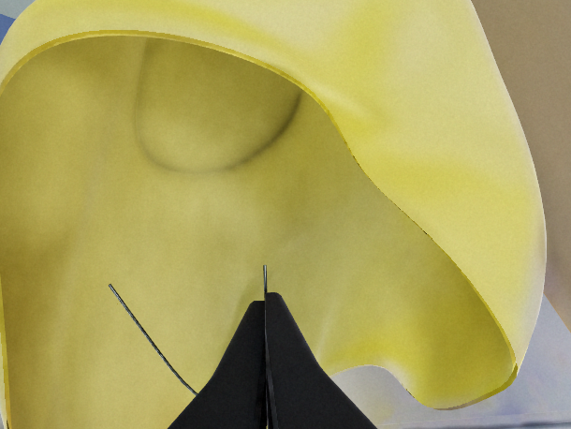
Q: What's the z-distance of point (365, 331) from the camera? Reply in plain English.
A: The camera is separated from point (365, 331) by 18.3 centimeters.
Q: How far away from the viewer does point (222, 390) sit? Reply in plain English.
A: Along the camera's viewing axis, point (222, 390) is 7.7 centimeters out.
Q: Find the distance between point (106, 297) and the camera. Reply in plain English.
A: From the lens, point (106, 297) is about 29.0 centimeters away.
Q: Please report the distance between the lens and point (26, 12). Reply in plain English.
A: Point (26, 12) lies at roughly 12.2 centimeters from the camera.
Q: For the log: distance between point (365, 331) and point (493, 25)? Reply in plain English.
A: Point (365, 331) and point (493, 25) are 14.7 centimeters apart.
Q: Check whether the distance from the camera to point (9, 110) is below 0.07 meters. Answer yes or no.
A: no
